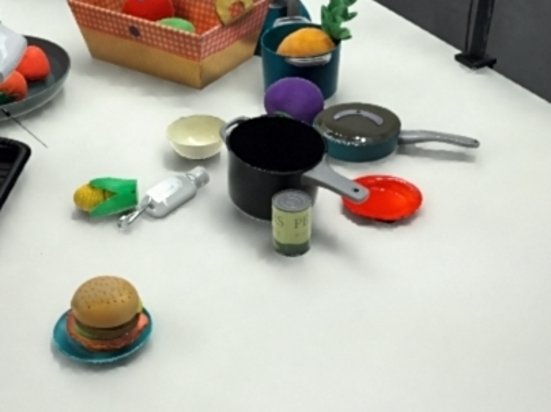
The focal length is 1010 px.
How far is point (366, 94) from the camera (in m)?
1.444
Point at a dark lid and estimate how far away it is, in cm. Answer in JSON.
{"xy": [363, 120], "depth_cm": 130.6}
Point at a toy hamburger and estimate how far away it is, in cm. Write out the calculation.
Position in the image: (95, 324)
Opposite edges: (66, 329), (139, 298)
Apparent size = sqrt((139 - 66)**2 + (329 - 298)**2) = 79 px
True size ~ 8.0 cm
Depth = focal length * true size / apparent size = 1010 * 8.0 / 79 = 102.3 cm
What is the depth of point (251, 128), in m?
1.214
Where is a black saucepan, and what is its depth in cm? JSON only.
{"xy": [283, 165], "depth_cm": 125.1}
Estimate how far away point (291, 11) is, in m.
1.521
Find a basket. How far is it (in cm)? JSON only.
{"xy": [155, 48], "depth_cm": 147.2}
